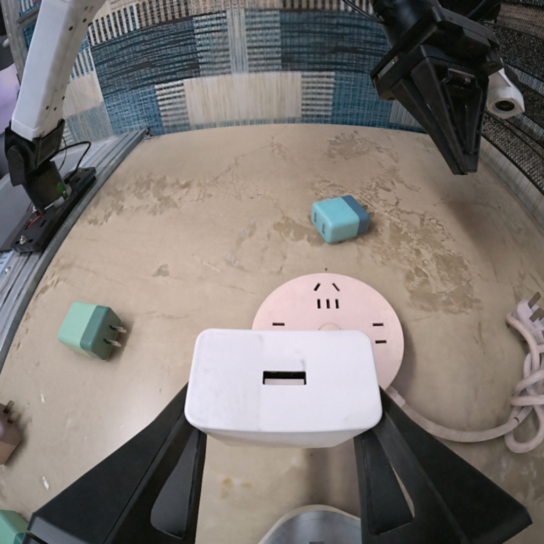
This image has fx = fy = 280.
Q1. I'm curious how wide the blue plug at (340, 221) is. Round it.
A1. 2 inches

Q2. Depth to the blue plug at (340, 221), please. Round it.
A2. 10 inches

Q3. i need the depth for the green plug at (93, 333)
Round it.
A3. 7 inches

Q4. Which is further off, the power strip cord at (482, 434) or the white plug at (302, 403)?
A4. The power strip cord

